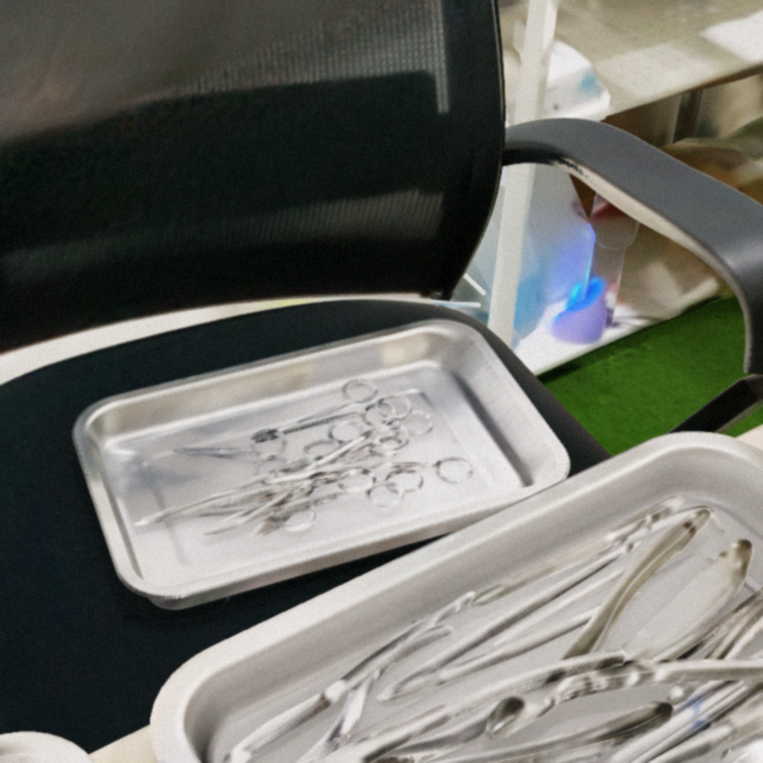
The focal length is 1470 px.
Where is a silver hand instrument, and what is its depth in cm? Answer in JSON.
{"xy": [362, 671], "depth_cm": 58.1}
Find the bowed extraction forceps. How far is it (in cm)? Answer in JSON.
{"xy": [539, 703], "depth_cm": 56.5}
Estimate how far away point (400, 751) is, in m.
0.555
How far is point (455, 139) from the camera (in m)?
1.168
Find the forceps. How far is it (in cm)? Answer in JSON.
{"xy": [353, 717], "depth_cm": 56.6}
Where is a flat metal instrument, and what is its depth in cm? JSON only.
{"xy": [676, 615], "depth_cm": 61.9}
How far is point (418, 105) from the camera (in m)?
1.148
